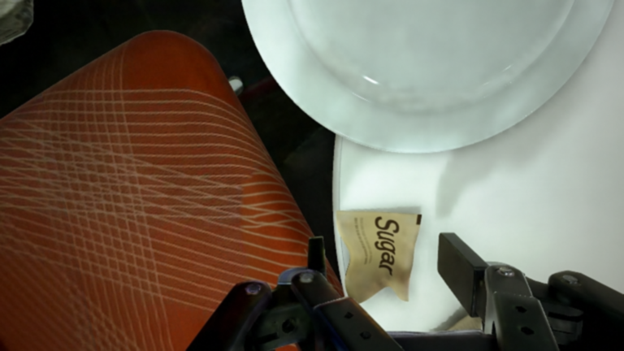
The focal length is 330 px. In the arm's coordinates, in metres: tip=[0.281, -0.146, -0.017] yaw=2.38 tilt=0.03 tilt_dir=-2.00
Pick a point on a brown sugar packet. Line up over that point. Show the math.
Brown sugar packet: at (381, 244)
Going straight down, the gripper lands at: (373, 236)
Error right in the image ≈ 0.005 m
Error up in the image ≈ -0.005 m
Image right, in the arm's axes = (cos(yaw), sin(yaw)) = (cos(2.38), sin(2.38)) = (-0.724, 0.690)
Image up, in the arm's axes = (-sin(yaw), cos(yaw)) = (-0.690, -0.724)
Move = error right * image right + error up * image up = 0.005 * (-0.724, 0.690) + (-0.005) * (-0.690, -0.724) = (0.000, 0.007) m
Goal = tip + move = (0.281, -0.146) + (0.000, 0.007) = (0.281, -0.139) m
Distance to move = sqrt(0.000^2 + 0.007^2) = 0.007 m
Lined up before the move (within 0.02 m)? 0.007 < 0.02, so yes
